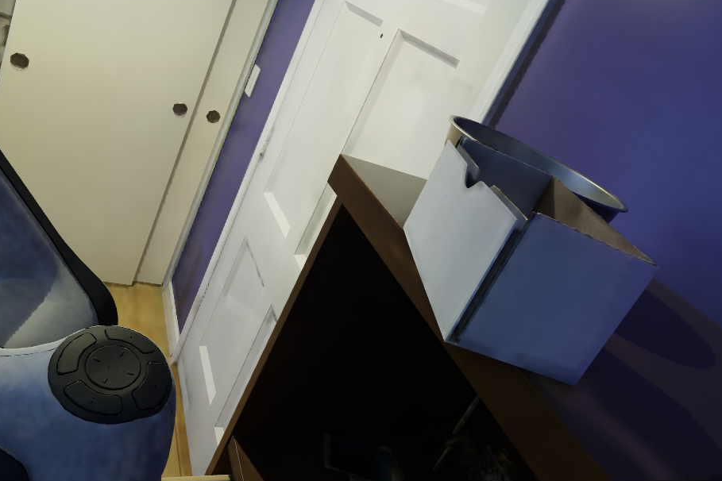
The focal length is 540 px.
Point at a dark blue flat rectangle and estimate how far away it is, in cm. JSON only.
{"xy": [357, 452], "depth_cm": 70.7}
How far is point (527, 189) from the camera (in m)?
0.407
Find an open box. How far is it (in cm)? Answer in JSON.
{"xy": [527, 303], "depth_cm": 28.6}
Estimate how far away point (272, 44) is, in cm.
213.3
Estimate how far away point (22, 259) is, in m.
0.388
